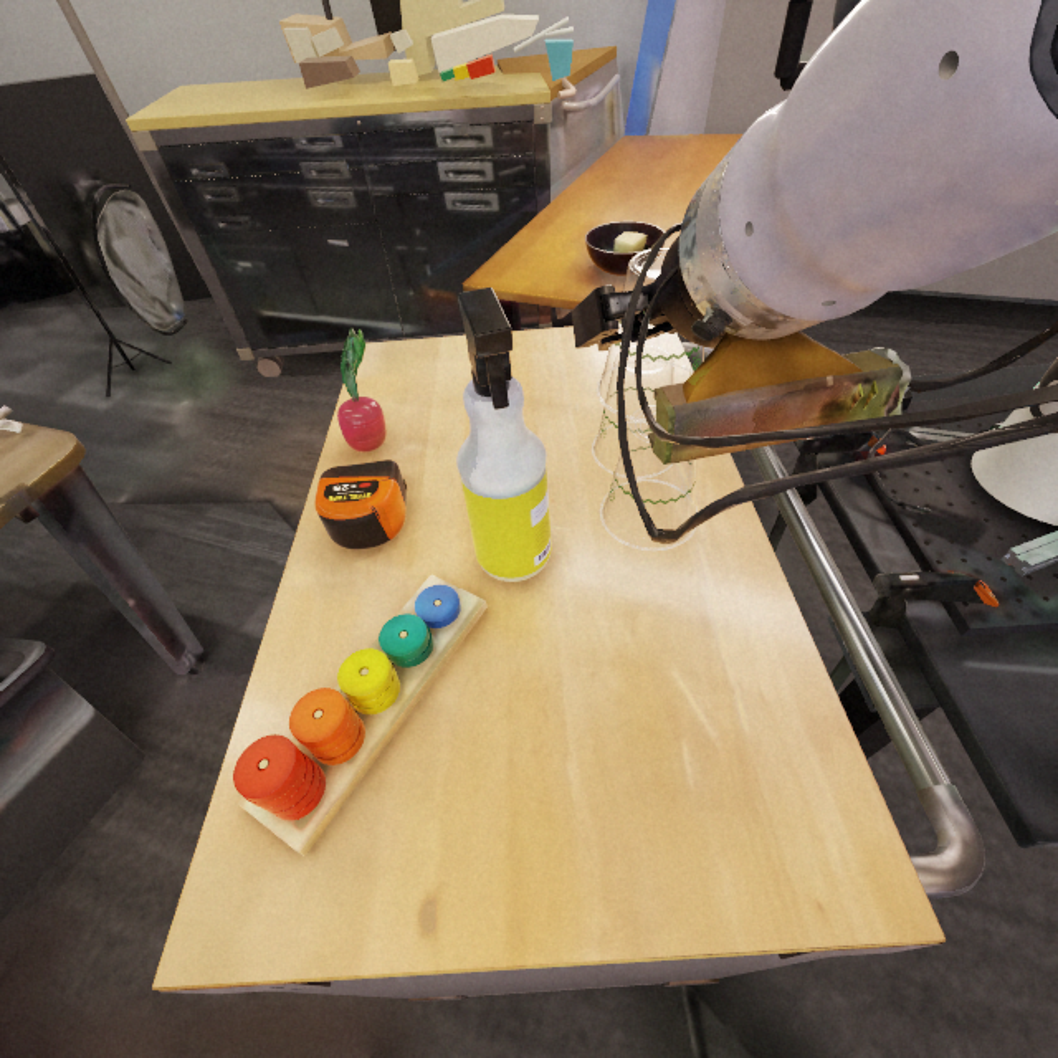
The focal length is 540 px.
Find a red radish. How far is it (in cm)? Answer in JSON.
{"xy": [366, 419], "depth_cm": 58.6}
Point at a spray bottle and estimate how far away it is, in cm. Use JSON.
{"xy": [500, 471], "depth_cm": 38.7}
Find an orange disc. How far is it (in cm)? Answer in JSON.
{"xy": [308, 729], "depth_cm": 35.2}
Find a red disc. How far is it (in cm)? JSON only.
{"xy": [278, 781], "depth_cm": 32.1}
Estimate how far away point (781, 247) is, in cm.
20.0
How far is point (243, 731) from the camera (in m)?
0.409
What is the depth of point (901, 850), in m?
0.332
